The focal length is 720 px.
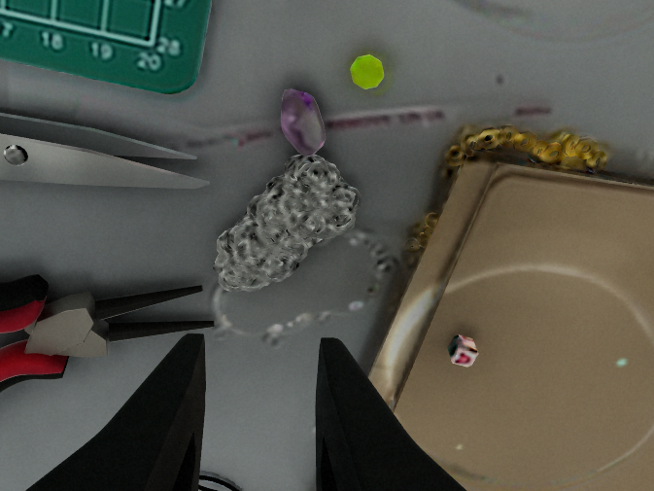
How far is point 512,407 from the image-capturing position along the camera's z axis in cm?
20.1

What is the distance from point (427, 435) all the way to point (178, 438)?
0.130 meters

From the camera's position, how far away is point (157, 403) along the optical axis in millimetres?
86

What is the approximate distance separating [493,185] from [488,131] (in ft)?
0.039

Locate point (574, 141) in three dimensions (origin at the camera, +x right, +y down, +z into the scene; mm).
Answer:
(55, -23, 163)

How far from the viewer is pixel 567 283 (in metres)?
0.178

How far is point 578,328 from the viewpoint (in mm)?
186

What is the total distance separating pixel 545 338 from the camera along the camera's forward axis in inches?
7.39

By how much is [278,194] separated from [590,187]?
70 millimetres

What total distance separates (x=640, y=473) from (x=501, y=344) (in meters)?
0.068

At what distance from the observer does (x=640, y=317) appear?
18.5 centimetres

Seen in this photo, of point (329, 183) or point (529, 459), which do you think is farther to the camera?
point (529, 459)

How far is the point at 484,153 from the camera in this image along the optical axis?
0.532 ft

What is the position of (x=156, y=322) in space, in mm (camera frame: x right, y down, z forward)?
(-44, 19, 184)

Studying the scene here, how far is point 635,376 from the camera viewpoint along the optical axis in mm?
197

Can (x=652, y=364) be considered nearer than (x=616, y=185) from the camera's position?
No

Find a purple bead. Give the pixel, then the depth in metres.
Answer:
(294, 114), 0.150 metres

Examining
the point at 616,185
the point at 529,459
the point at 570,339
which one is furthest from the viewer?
the point at 529,459
